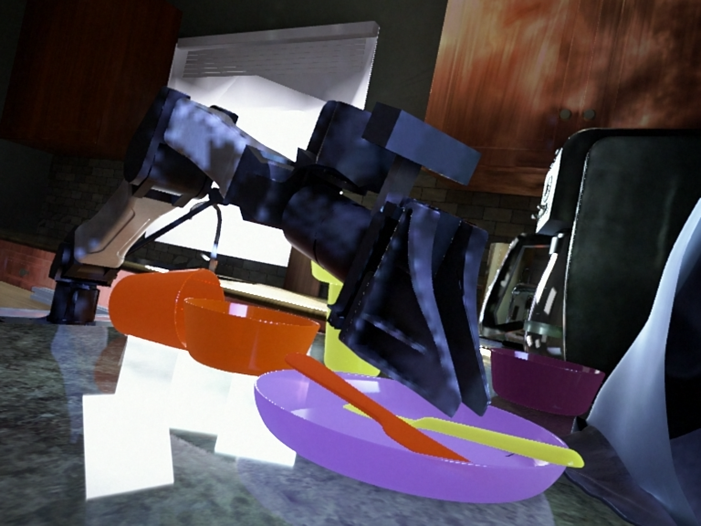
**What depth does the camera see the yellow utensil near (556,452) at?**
27.2 centimeters

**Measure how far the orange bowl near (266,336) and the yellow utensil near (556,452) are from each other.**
23.9 centimeters

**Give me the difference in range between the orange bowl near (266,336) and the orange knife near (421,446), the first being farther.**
13.3 centimeters

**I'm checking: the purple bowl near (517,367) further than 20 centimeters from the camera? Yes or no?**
Yes

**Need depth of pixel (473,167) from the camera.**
40.7 centimeters

